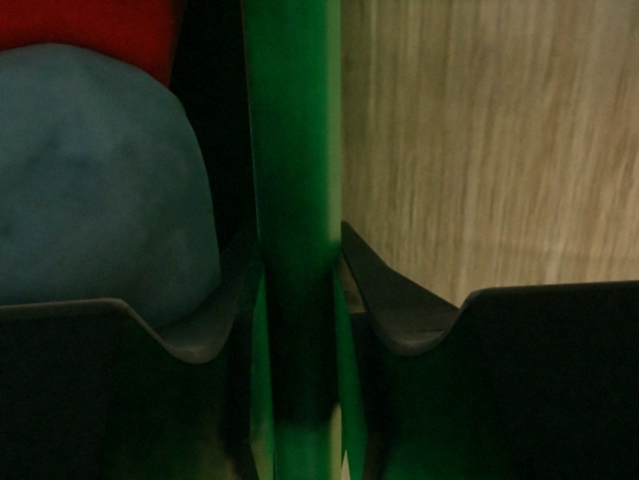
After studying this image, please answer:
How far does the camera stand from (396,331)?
0.080m

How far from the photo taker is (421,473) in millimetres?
61

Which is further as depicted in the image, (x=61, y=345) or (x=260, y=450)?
(x=260, y=450)

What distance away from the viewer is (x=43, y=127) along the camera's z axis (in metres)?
0.071

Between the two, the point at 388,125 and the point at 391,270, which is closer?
the point at 391,270

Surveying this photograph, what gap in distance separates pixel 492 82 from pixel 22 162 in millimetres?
112

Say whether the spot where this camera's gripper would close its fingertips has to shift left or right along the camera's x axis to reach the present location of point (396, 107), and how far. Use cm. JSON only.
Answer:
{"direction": "right", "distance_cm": 2.3}

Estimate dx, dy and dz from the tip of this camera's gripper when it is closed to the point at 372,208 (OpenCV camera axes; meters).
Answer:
(0.019, -0.003, 0.031)

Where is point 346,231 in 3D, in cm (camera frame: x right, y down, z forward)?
(0.5, -0.2, 13.8)

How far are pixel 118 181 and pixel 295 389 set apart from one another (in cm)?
6.5

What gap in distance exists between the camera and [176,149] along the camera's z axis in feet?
0.282

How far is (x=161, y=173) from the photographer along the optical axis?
8.2cm

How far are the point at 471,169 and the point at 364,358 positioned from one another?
0.089m

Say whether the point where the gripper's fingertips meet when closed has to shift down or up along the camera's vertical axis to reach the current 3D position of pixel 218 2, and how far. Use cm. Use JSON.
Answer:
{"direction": "up", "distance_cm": 4.1}

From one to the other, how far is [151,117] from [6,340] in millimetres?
51

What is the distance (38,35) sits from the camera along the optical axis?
77mm

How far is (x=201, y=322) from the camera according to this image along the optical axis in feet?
0.285

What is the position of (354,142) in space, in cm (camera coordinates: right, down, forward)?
(0.8, -2.4, 16.9)

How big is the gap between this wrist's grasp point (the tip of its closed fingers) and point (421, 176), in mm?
40

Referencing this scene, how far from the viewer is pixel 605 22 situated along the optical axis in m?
0.142

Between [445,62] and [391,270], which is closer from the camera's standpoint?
[391,270]

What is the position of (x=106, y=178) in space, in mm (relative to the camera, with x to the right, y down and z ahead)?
(-23, -6, 73)

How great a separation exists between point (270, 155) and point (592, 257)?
0.330ft

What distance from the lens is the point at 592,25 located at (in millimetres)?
143

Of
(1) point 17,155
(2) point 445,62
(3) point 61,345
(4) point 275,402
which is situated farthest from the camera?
(2) point 445,62

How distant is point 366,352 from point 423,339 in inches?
0.65

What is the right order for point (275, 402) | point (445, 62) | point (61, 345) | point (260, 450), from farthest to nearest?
point (445, 62), point (275, 402), point (260, 450), point (61, 345)
